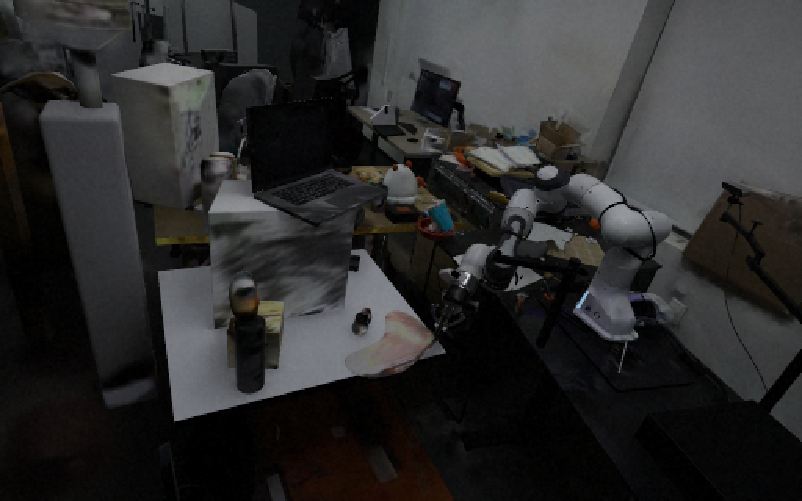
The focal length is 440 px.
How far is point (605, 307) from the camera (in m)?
1.448
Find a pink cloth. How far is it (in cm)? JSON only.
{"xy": [397, 351], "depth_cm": 143.2}
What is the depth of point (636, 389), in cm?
131.0
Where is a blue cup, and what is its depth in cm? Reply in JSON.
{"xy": [444, 226], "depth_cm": 192.3}
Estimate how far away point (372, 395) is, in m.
2.092
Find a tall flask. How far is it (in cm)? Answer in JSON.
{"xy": [251, 331], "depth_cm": 109.3}
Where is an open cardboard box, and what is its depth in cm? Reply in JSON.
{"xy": [563, 141], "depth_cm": 270.3}
